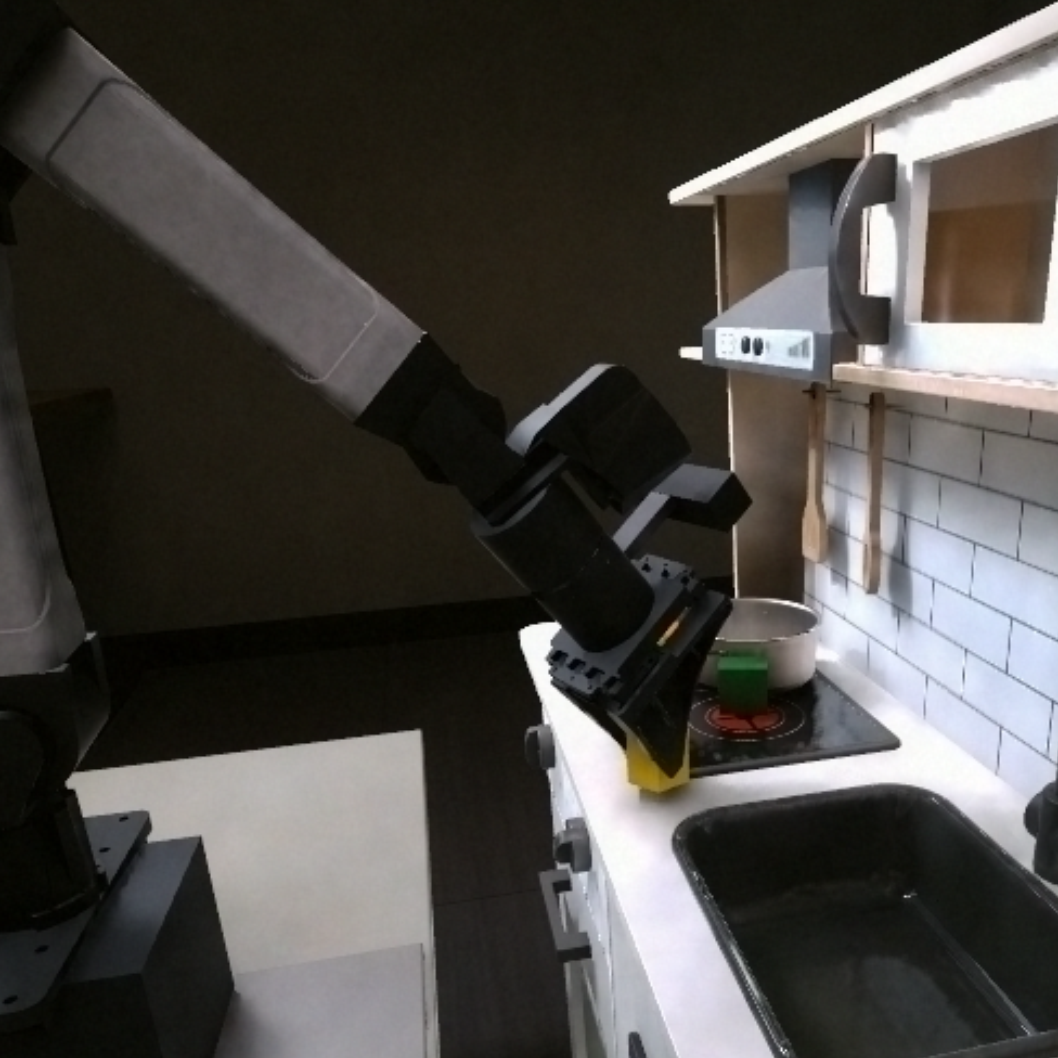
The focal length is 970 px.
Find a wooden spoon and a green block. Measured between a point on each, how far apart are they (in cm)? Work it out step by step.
Wooden spoon: pixel (876, 402), depth ≈ 70.4 cm
Green block: pixel (749, 681), depth ≈ 74.1 cm
Offset in the image plane ≈ 22.2 cm
Depth offset = 74.1 − 70.4 = 3.7 cm
Total distance = √(offset in the image plane² + depth offset²) = √(22.2² + 3.7²) = 22.5 cm
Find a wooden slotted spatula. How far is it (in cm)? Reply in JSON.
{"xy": [816, 508], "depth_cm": 83.9}
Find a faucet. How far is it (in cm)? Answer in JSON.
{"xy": [1043, 814], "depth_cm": 52.2}
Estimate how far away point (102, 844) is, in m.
0.59
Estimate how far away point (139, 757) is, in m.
2.07
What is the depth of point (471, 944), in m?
1.41
